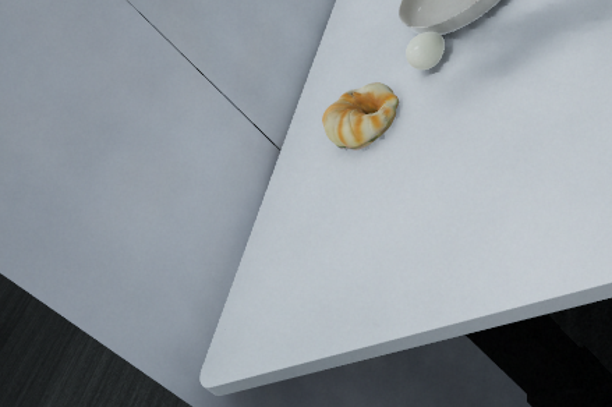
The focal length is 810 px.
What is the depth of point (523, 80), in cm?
94.4
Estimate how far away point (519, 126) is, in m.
0.889
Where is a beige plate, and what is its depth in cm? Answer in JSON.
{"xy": [439, 0], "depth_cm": 121.8}
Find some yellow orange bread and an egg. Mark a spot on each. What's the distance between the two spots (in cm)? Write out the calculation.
Yellow orange bread: pixel (353, 127), depth ≈ 105.7 cm
Egg: pixel (424, 56), depth ≈ 107.0 cm
Offset across the image ≈ 13.2 cm
Depth offset = 107.0 - 105.7 = 1.3 cm
Distance = √(offset across the image² + depth offset²) = √(13.2² + 1.3²) = 13.3 cm
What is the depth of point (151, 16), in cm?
111.1
